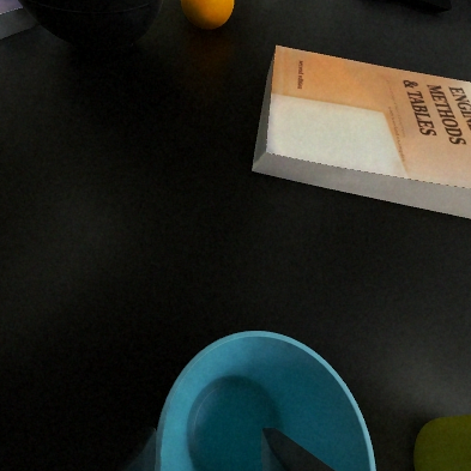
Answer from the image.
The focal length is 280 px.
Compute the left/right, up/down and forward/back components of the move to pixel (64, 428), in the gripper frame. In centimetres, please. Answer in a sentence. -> Go 8.5cm left, 3.8cm down and 8.5cm forward.
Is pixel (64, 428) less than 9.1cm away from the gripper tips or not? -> no
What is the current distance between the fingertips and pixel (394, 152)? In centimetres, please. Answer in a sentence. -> That's about 28.8cm.
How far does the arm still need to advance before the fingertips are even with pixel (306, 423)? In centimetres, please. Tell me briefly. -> Something like 6.2cm.
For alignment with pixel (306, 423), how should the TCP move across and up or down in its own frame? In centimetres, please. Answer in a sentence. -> You'd move 4.6cm right and 2.4cm down.
